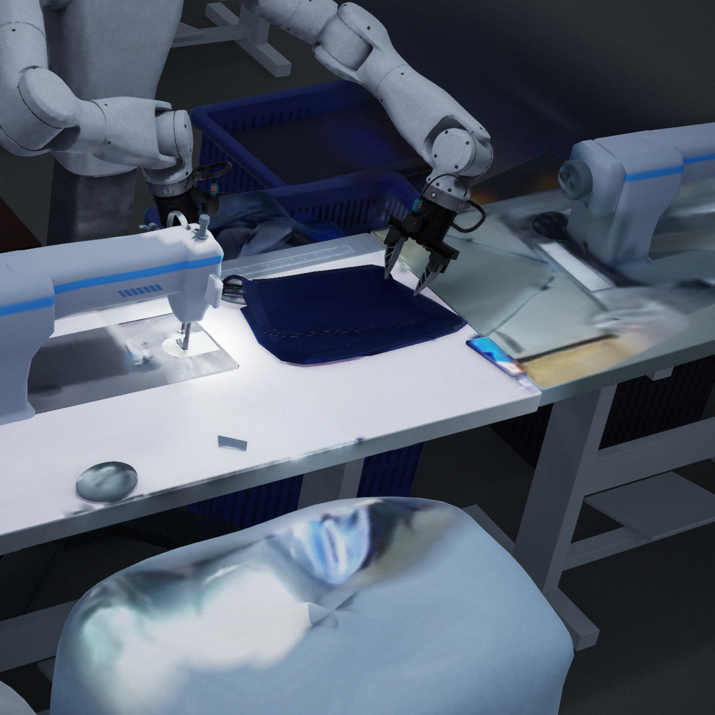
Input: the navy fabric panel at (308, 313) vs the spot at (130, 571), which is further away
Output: The navy fabric panel at (308, 313)
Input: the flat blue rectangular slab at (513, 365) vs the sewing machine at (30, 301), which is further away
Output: The flat blue rectangular slab
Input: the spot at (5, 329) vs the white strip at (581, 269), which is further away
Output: The white strip at (581, 269)
